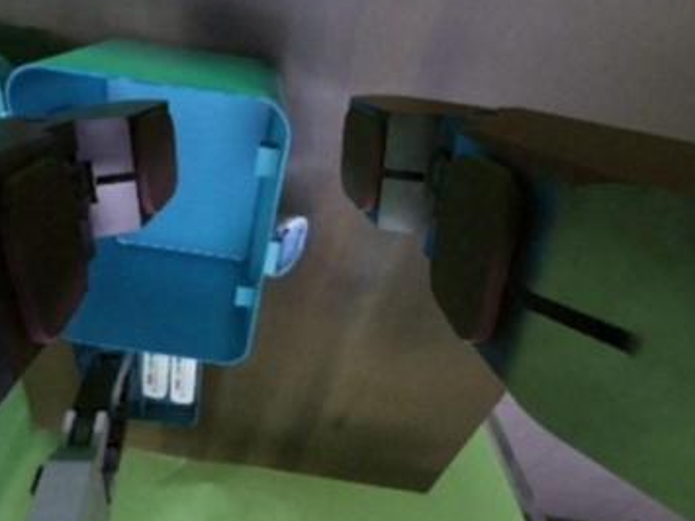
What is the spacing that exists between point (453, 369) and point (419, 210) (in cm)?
48.4

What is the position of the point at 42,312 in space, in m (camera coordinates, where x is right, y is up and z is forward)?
(-0.049, -0.009, 0.056)

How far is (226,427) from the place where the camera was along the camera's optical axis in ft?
2.01

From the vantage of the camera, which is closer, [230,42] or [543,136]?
[543,136]

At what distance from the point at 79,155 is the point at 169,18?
0.828ft

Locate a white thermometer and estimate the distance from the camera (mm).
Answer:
(151,371), 489 mm

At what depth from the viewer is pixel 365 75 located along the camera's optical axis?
327 millimetres

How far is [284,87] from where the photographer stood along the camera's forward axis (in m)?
0.32

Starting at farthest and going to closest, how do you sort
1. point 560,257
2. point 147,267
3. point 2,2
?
point 147,267 > point 2,2 > point 560,257

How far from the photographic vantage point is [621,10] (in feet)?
1.09

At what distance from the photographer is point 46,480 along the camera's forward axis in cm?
29.7

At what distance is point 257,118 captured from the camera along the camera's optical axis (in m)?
0.33

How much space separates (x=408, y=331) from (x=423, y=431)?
20.7 cm

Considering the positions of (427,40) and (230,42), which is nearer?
(230,42)

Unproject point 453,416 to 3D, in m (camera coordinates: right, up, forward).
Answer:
(0.125, -0.204, 0.633)

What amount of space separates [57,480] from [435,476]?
0.58 metres

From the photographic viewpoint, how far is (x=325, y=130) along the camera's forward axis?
13.77 inches

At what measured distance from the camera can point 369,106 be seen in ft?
0.40
